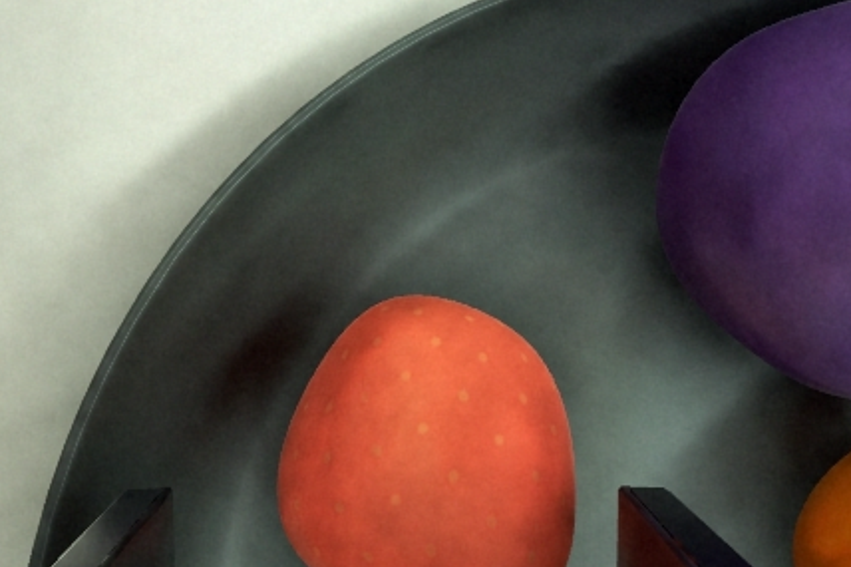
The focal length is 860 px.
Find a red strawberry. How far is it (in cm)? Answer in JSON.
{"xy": [382, 500], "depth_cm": 12.0}
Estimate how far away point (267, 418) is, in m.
0.163
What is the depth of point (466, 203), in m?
0.172
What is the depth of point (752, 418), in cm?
17.3
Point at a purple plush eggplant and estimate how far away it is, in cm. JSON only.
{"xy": [842, 188], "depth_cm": 12.2}
